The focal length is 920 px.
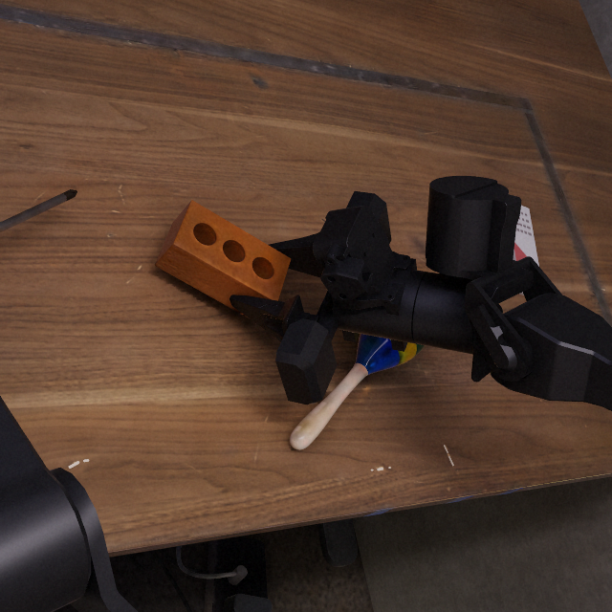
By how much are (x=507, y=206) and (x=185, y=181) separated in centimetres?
31.5

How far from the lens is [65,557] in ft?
0.801

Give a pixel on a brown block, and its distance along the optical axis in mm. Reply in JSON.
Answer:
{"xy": [225, 271], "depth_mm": 735}

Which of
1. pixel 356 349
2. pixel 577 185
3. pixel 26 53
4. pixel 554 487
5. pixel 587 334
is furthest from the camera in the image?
pixel 554 487

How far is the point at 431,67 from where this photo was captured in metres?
1.111

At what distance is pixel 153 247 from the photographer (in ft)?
2.546

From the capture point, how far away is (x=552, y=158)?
1172 millimetres

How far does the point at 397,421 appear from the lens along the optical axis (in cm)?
84.2

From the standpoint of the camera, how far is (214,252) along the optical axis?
737mm

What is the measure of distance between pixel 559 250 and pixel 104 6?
1.922 ft

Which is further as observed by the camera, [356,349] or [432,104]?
[432,104]

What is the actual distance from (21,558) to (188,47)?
737mm

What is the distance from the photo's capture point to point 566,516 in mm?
1408

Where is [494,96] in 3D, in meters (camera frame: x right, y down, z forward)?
(0.239, -0.265, 1.160)

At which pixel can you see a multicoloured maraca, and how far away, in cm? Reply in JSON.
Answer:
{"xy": [367, 358], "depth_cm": 81.0}

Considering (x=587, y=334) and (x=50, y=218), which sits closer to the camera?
(x=587, y=334)

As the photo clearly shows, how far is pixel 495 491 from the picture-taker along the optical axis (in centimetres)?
87.4

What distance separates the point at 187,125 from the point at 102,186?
0.402ft

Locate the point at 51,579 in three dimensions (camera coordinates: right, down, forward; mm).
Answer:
(-67, 72, 242)
